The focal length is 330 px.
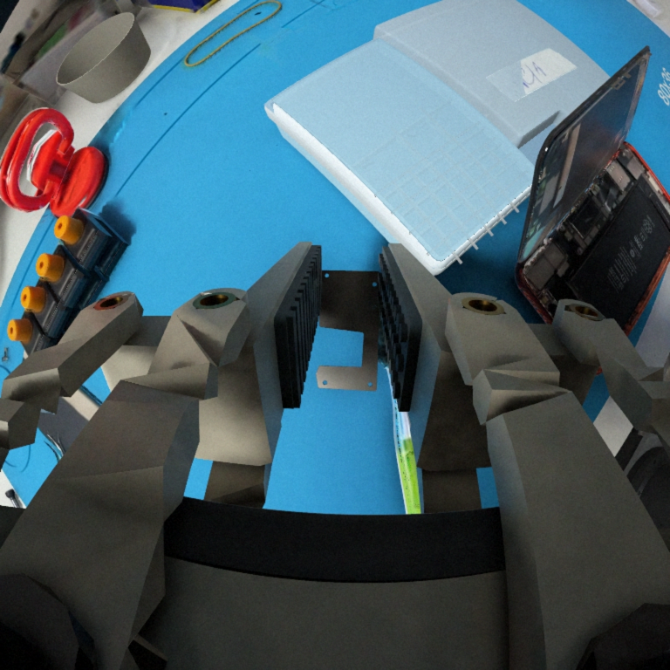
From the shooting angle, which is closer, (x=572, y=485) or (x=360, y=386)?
(x=572, y=485)

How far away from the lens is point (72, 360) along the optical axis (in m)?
0.030

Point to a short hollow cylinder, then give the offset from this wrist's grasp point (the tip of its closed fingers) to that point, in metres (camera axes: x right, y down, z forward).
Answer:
(80, 71), offset (-0.217, -0.202, 0.054)

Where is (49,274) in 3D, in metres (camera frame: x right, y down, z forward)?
(-0.157, -0.033, 0.133)

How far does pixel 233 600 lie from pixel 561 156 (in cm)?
12.9

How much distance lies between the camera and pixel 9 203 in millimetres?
117

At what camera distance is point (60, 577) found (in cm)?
1.0

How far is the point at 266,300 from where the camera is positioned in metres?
0.056

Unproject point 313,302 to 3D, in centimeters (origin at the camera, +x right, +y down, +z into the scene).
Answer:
(-0.5, -0.8, 8.3)

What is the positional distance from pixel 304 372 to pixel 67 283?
6.40 inches

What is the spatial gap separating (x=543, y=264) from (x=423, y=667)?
6.51 inches

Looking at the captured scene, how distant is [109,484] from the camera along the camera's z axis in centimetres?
1.6

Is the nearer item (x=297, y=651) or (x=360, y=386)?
(x=297, y=651)

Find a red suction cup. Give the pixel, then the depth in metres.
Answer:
[57,161], 0.133 metres

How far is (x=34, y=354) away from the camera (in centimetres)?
2.9

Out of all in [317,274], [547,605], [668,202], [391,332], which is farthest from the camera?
[668,202]

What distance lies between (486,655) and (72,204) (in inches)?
9.86

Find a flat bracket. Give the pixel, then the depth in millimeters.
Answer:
(342, 296), 107 millimeters

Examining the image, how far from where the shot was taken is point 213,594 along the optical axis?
14 mm

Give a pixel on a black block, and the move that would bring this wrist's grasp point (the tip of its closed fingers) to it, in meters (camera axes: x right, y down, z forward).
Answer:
(94, 244), offset (-0.132, -0.030, 0.039)

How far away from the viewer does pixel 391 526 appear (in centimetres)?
2.0
